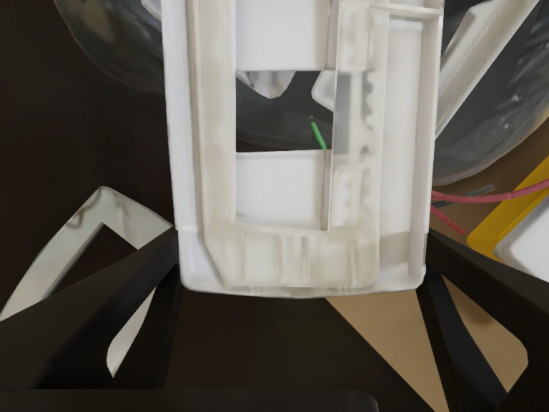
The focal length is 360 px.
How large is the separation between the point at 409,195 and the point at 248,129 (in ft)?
0.31

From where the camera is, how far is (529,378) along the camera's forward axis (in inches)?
2.95

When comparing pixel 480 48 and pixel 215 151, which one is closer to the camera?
pixel 215 151

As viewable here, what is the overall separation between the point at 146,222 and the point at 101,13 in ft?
0.37

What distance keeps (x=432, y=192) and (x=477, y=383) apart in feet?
0.28

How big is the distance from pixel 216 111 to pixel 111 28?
90 millimetres

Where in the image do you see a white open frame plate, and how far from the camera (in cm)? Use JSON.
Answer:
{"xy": [43, 275], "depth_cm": 22.5}

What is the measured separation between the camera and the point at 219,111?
11.4 cm

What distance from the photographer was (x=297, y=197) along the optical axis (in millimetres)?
122

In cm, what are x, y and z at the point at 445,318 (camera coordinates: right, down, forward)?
(5.4, 3.5, 11.3)

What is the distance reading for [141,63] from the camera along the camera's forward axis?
0.18m

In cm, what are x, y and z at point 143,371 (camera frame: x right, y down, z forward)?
(-3.8, 4.8, 10.5)

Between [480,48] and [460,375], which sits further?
[480,48]

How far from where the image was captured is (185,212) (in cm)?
12.3

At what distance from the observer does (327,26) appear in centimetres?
11.1

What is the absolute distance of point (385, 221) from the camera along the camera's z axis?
0.404 ft

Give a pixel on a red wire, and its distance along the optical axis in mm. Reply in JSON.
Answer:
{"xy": [542, 185], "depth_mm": 147}

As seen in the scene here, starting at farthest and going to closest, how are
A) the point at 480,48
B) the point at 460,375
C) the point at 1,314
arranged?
the point at 1,314 → the point at 480,48 → the point at 460,375

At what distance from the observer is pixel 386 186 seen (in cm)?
12.1
